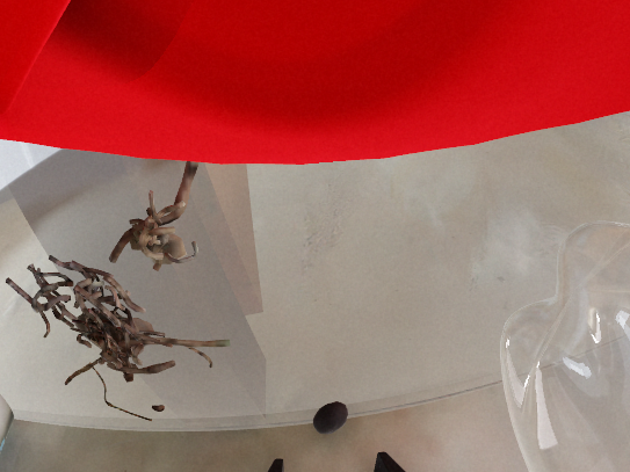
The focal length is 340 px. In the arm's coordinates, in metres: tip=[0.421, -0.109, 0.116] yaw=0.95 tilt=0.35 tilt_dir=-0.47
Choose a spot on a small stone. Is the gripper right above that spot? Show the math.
Small stone: at (321, 422)
Where the gripper would land: (324, 422)
Gap right in the image ≈ -0.001 m
Gap up in the image ≈ -0.001 m
Image right, in the arm's axes = (cos(yaw), sin(yaw)) = (cos(0.95), sin(0.95)) = (0.582, 0.813)
Image up, in the arm's axes = (-sin(yaw), cos(yaw)) = (-0.813, 0.582)
Move = gap right · image right + gap up · image up = -0.001 · (0.582, 0.813) + (-0.001) · (-0.813, 0.582) = (0.000, -0.001) m
Target = tip + move = (0.421, -0.109) + (0.000, -0.001) = (0.421, -0.110) m
Distance to move = √(0.000² + (-0.001)²) = 0.001 m
Lined up (within 0.02 m)? 0.001 < 0.02, so yes
